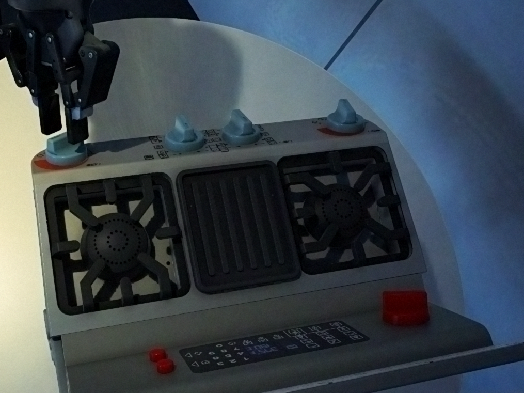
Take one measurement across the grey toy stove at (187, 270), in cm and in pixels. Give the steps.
Physical span ~ 36.5 cm
Endpoints: (44, 298), (414, 226)
Span in the image = sqrt((414 - 44)**2 + (298 - 226)**2) = 377 px
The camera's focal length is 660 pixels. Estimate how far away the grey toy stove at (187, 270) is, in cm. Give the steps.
Distance = focal length * physical span / span in the image = 660 * 36.5 / 377 = 63.9 cm
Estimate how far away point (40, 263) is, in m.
0.958
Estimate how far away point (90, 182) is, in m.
0.630
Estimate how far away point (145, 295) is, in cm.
60.7
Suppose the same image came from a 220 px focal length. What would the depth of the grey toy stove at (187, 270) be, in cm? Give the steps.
Distance = focal length * physical span / span in the image = 220 * 36.5 / 377 = 21.3 cm
